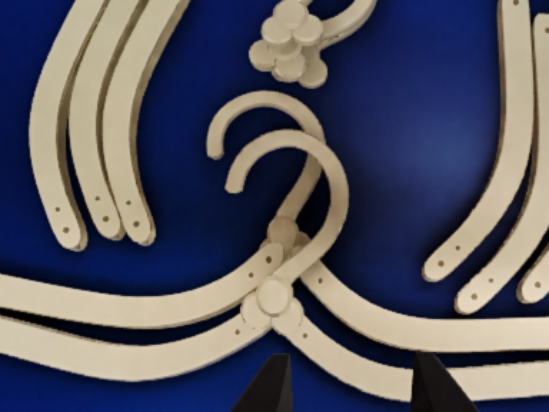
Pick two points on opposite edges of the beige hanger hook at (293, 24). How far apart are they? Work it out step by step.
Physical span ≈ 2.2 cm
Endpoints: (263, 24), (321, 24)
Apparent span = 321 − 263 = 58 px
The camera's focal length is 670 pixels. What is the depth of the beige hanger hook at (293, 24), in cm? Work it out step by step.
Depth = focal length × physical span / apparent span = 670 × 2.2 / 58 = 25.4 cm
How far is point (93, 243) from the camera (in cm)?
26.2
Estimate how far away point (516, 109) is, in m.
0.266
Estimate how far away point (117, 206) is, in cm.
25.5
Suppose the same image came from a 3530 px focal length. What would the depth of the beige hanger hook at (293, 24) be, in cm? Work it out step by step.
Depth = focal length × physical span / apparent span = 3530 × 2.2 / 58 = 133.9 cm
